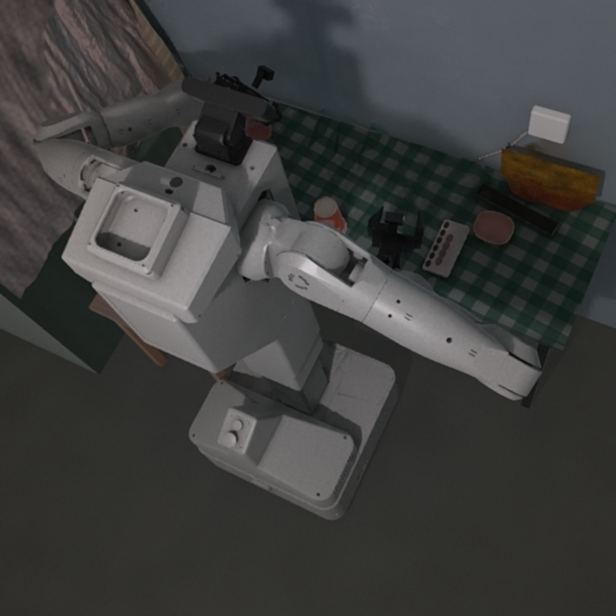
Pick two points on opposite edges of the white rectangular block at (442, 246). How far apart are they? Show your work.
True size ≈ 7.2 cm
Endpoints: (434, 242), (458, 253)
Apparent size = sqrt((458 - 434)^2 + (253 - 242)^2) = 26 px
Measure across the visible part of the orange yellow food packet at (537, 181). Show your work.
True size ≈ 24.8 cm
Endpoints: (500, 170), (595, 198)
Apparent size = sqrt((595 - 500)^2 + (198 - 170)^2) = 99 px
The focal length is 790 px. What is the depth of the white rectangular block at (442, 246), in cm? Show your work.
Depth = focal length * true size / apparent size = 790 * 7.2 / 26 = 218.8 cm
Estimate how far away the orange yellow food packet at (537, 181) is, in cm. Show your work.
Depth = focal length * true size / apparent size = 790 * 24.8 / 99 = 197.9 cm
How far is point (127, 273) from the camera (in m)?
1.32
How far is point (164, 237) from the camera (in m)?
1.27
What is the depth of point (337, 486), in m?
2.30
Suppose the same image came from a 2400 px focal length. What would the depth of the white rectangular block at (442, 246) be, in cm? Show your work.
Depth = focal length * true size / apparent size = 2400 * 7.2 / 26 = 664.6 cm
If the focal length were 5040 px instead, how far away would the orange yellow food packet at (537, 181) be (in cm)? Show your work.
Depth = focal length * true size / apparent size = 5040 * 24.8 / 99 = 1262.5 cm
